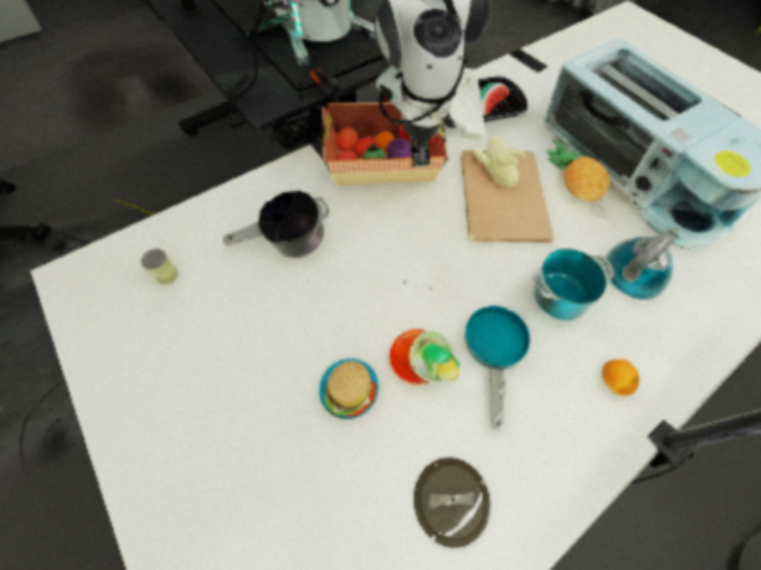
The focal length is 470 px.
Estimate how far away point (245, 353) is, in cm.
80.9
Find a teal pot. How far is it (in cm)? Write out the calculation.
Location: (556, 277)
Edge pixels: (541, 309), (595, 255)
Size in pixels = √((595 - 541)² + (309 - 255)²) = 76 px
Actual size ≈ 13.9 cm
Depth = focal length · actual size / size in pixels = 470 · 13.9 / 76 = 86.0 cm
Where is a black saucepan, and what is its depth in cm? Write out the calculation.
Location: (277, 222)
Edge pixels: (272, 246), (282, 192)
Size in pixels = √((282 - 272)² + (246 - 192)²) = 55 px
Actual size ≈ 11.1 cm
Depth = focal length · actual size / size in pixels = 470 · 11.1 / 55 = 94.9 cm
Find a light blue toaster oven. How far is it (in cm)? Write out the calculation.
Location: (644, 128)
Edge pixels: (557, 80), (751, 209)
Size in pixels = √((751 - 557)² + (209 - 80)²) = 233 px
Actual size ≈ 46.1 cm
Depth = focal length · actual size / size in pixels = 470 · 46.1 / 233 = 93.0 cm
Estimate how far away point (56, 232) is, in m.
1.841
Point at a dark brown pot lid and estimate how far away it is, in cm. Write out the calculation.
Location: (443, 502)
Edge pixels: (414, 502), (490, 502)
Size in pixels = 490 - 414 = 76 px
Actual size ≈ 11.3 cm
Depth = focal length · actual size / size in pixels = 470 · 11.3 / 76 = 69.9 cm
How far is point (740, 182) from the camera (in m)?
0.818
